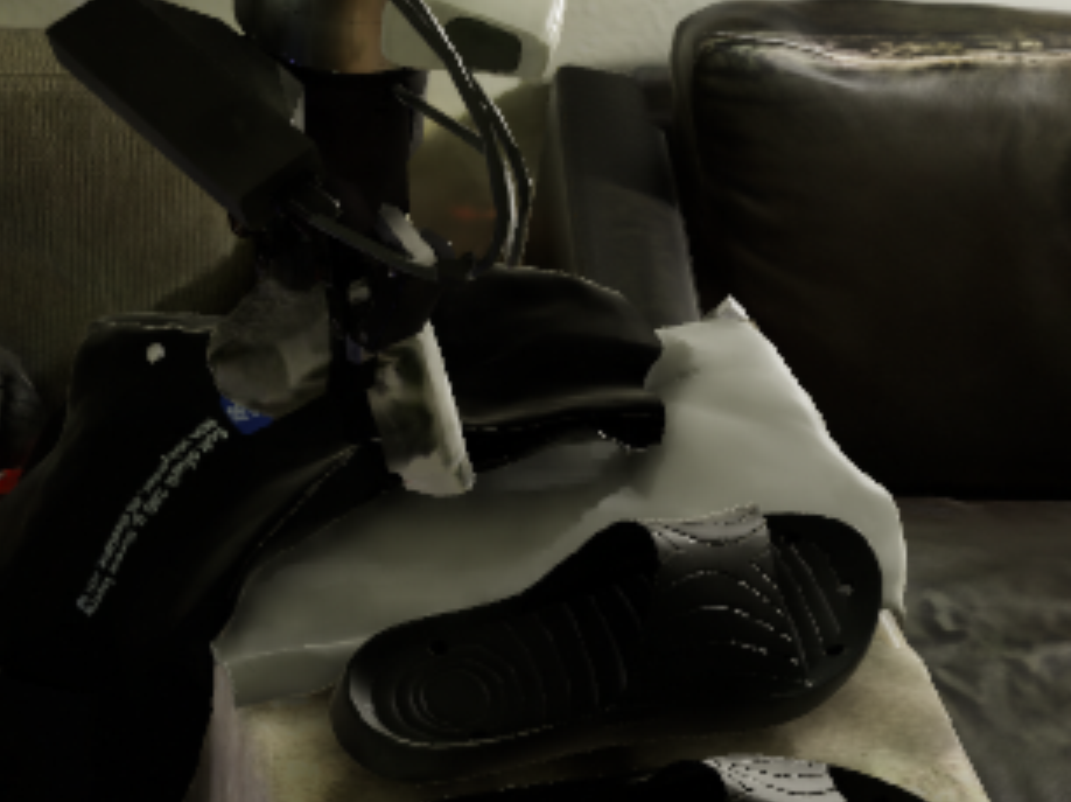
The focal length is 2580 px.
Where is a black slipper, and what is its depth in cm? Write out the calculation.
Location: (621, 611)
Opposite edges: (336, 685), (881, 593)
Size in the image = sqrt((881 - 336)**2 + (685 - 593)**2) = 553 px
Actual size ~ 29.1 cm
Distance from the camera = focal length * actual size / size in the image = 2580 * 29.1 / 553 = 135.8 cm
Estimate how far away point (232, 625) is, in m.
1.32
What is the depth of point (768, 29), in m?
2.28
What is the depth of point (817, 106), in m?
2.28
